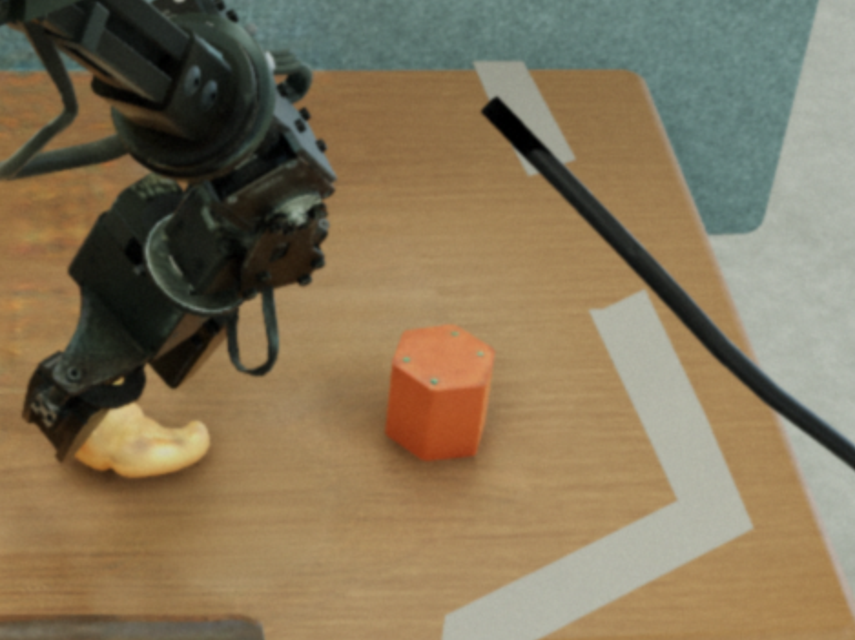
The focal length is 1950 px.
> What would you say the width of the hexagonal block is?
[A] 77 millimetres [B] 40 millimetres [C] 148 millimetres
[B] 40 millimetres
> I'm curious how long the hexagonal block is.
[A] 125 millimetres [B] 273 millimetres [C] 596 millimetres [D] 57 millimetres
[D] 57 millimetres
